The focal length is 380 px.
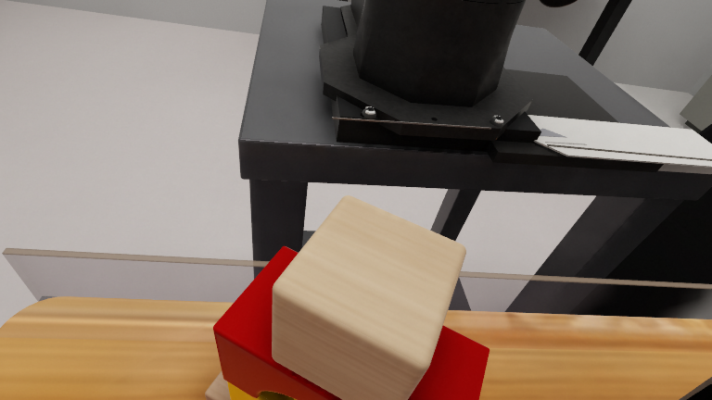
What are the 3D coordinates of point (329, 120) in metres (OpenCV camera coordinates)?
(-0.018, -0.054, 0.261)

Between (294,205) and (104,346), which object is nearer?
(104,346)

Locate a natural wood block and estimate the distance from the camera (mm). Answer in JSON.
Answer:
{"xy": [365, 347], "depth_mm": 62}

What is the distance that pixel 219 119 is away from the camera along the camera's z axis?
1497 mm

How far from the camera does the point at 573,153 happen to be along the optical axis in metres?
0.256

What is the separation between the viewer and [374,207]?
82 mm

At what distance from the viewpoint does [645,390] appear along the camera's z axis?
0.173 meters

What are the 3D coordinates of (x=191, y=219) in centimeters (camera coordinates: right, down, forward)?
(-48.0, 5.8, 110.6)

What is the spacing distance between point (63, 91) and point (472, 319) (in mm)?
1822

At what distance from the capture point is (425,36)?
0.222m

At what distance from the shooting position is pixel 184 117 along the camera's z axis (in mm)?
1473

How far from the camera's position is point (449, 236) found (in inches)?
29.10

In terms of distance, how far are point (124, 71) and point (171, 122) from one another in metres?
0.461

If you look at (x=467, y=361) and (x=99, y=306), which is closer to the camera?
(x=467, y=361)

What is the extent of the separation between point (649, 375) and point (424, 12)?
217 mm

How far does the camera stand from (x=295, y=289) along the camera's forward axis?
0.064m

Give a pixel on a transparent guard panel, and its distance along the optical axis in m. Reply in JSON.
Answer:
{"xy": [102, 256], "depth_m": 0.150}

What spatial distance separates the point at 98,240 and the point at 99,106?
699mm

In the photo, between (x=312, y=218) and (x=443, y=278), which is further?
(x=312, y=218)
